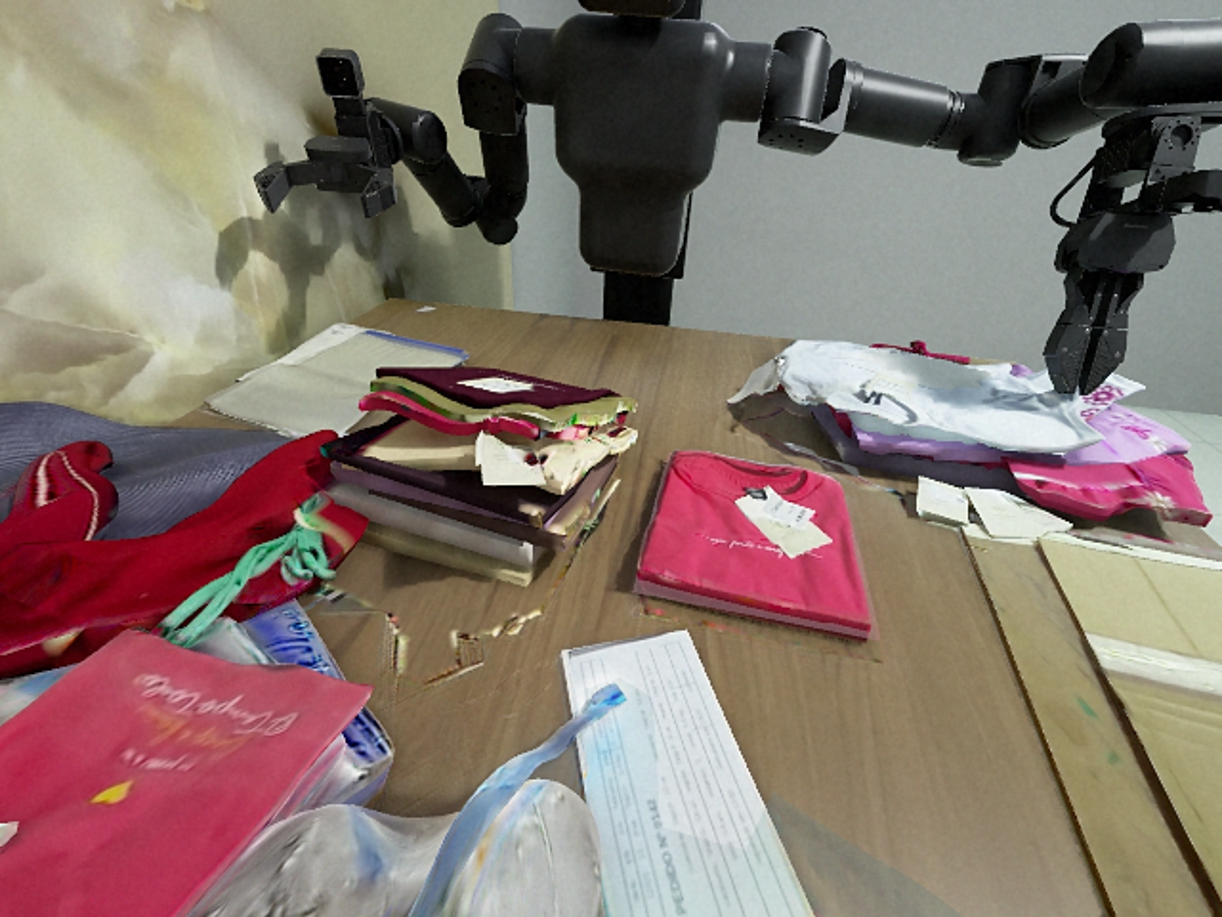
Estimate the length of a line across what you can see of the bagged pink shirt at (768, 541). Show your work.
Actual size ≈ 19.7 cm
Edges: (651, 517), (862, 561)
Size in pixels = sqrt((862 - 651)^2 + (561 - 517)^2) = 216 px
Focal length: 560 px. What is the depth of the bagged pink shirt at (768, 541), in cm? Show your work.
Distance from the camera = focal length * actual size / size in pixels = 560 * 19.7 / 216 = 51.1 cm
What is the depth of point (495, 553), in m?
0.499
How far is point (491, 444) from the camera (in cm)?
45.6
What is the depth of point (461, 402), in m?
0.503
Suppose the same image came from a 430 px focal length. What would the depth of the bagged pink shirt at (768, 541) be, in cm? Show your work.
Distance from the camera = focal length * actual size / size in pixels = 430 * 19.7 / 216 = 39.2 cm
